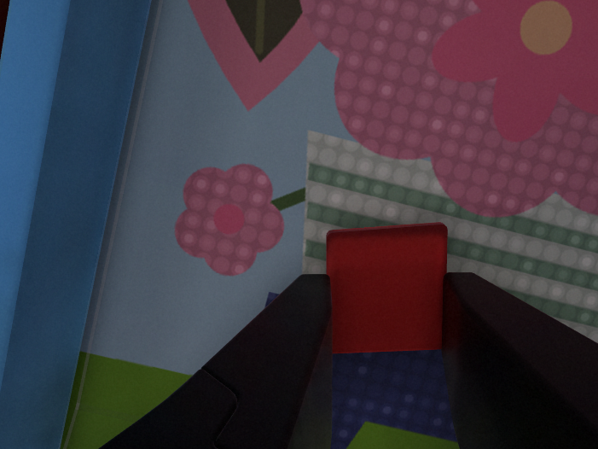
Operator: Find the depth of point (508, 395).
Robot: 81mm
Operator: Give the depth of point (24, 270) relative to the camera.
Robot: 106mm
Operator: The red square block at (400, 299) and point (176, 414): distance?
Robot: 48mm
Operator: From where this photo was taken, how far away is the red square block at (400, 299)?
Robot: 109mm
